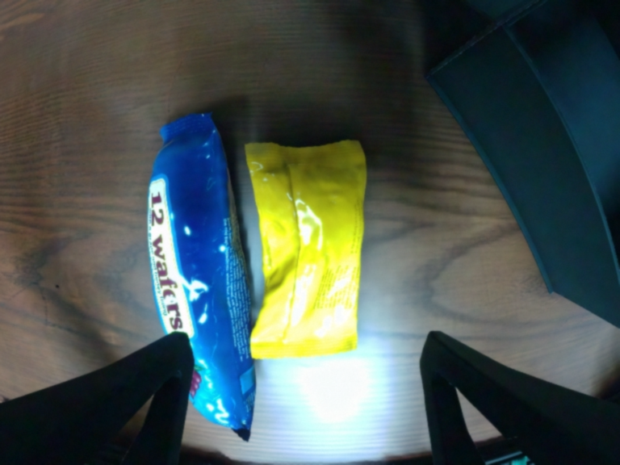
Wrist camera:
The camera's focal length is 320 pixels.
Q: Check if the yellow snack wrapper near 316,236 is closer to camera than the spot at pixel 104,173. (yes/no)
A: Yes
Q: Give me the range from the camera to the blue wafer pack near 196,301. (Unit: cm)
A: Around 14.9 cm
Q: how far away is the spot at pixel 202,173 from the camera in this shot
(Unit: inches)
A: Around 5.5 in
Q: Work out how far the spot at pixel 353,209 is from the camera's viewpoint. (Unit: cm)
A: Around 15.0 cm
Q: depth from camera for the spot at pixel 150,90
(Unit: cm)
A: Around 16.6 cm
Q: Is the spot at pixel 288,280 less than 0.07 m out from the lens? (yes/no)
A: No
